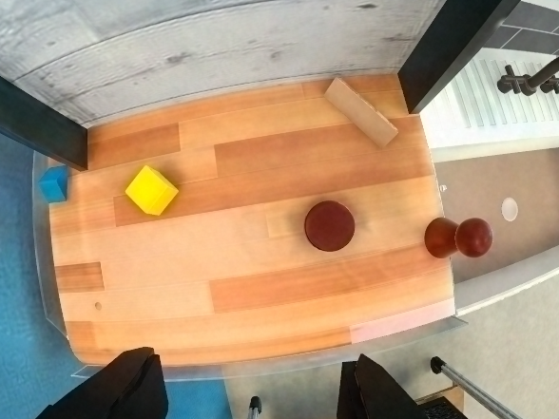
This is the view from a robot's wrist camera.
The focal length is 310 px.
How far in front of the tool tip does the long plain block at pixel (361, 109) sit along the approach axis, ignoring sideways offset? Answer: Roughly 0.193 m
How far sideways must you move the gripper to be aligned with the dark red cylinder? Answer: 0.047 m right
Can you tell me the distance from the gripper's fingers to the yellow cube? Answer: Roughly 0.194 m
What 3D move, in the hand's own frame, puts the fingertips on the blue triangular block at pixel (52, 187)? Answer: 0.222 m left, 0.049 m up, 0.177 m forward
Going 0.45 m along the direction the fingers point: short of the spot at (204, 178) still? Reply YES or NO. Answer: NO
Left/right offset of the long plain block at pixel (361, 109) with respect to the end effector? Answer: 0.080 m right
Still short of the dark red cylinder after the jaws advance 0.13 m straight ahead? Reply YES or NO. Answer: YES
Q: lateral offset of the spot at (204, 178) from the end effector's fingertips. Answer: 0.059 m left
